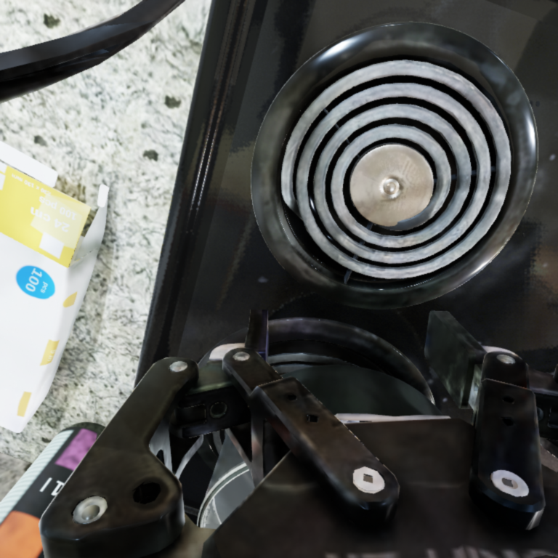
(1) Compare the depth of the stove burner coil at (391,205) and point (363,522). Which is farther?
Solution: The stove burner coil at (391,205)
(2) Need depth of point (361,160) from the camera. I need it in centimeters.
Solution: 25.7 centimetres
(3) what is distance of point (440,200) to the camera
I need it in centimeters.
Solution: 25.8 centimetres
(4) From where this photo was taken, how far away is point (269,270), in centimeters?
Solution: 31.1 centimetres
(5) Tell me if point (328,272) is beyond 19 centimetres from the camera.
Solution: Yes
